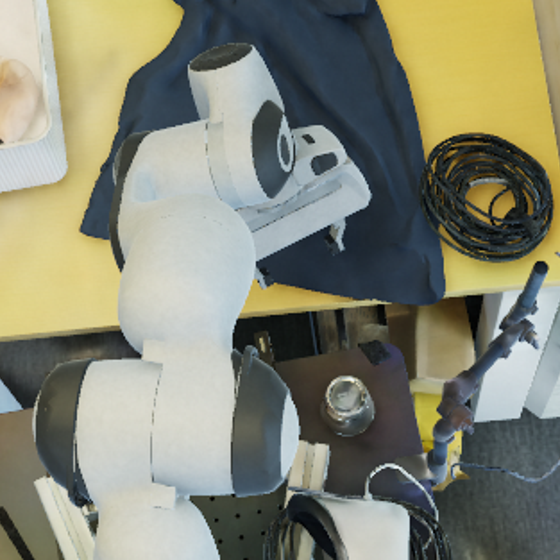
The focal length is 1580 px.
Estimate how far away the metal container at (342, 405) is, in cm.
184.8
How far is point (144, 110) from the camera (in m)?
2.04
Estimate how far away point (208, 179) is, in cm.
158.5
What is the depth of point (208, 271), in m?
1.30
